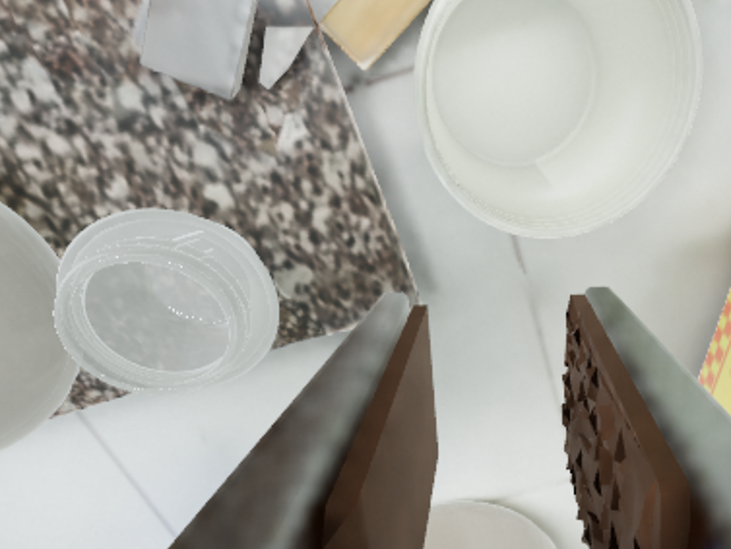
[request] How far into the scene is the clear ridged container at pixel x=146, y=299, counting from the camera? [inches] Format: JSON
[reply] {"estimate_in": 7.0}
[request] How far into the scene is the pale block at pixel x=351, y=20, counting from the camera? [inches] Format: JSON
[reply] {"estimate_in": 6.0}
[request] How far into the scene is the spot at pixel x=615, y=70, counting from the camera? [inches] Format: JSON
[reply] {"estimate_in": 5.8}
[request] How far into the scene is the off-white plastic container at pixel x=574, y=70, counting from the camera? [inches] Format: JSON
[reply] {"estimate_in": 6.4}
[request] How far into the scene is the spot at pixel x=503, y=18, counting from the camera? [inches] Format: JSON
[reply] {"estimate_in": 6.3}
